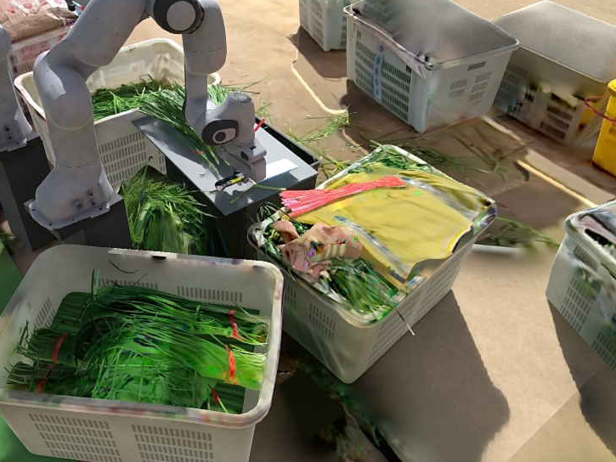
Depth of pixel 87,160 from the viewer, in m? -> Approx. 1.5 m
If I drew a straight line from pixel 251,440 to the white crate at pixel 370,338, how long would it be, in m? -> Approx. 0.4 m
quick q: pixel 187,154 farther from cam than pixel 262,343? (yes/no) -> Yes
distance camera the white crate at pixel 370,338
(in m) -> Approx. 1.6 m
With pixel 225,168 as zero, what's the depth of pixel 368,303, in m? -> Approx. -0.4 m
